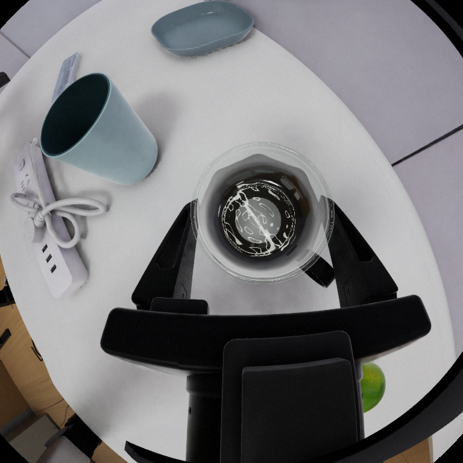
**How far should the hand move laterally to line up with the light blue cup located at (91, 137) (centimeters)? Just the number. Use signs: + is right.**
-10.5

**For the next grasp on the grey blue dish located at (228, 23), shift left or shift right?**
left

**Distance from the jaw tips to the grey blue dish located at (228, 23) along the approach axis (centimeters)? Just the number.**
27.4

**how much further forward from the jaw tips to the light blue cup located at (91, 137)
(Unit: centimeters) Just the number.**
1.2

